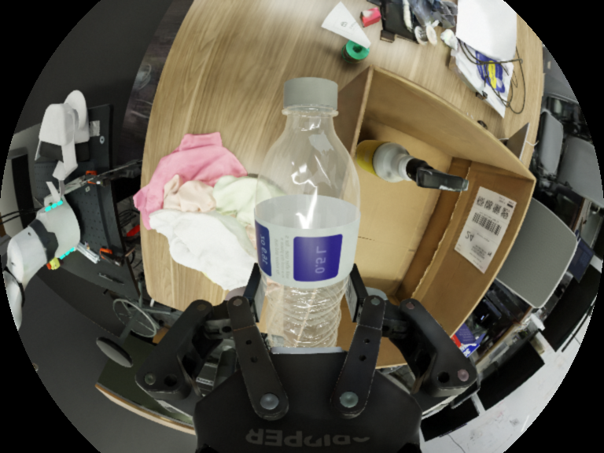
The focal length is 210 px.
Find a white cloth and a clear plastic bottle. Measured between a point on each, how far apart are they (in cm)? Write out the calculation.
White cloth: pixel (217, 235), depth ~ 38.2 cm
Clear plastic bottle: pixel (295, 248), depth ~ 10.0 cm
Offset across the image ~ 16.1 cm
Depth offset = 38.2 - 10.0 = 28.2 cm
Distance = sqrt(offset across the image**2 + depth offset**2) = sqrt(16.1**2 + 28.2**2) = 32.5 cm
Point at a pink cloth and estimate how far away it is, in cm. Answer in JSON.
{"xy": [196, 164], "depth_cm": 40.0}
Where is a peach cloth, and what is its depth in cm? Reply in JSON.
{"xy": [203, 196], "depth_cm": 36.9}
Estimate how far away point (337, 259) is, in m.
0.107
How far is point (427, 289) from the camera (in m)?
0.454
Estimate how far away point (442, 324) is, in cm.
36.8
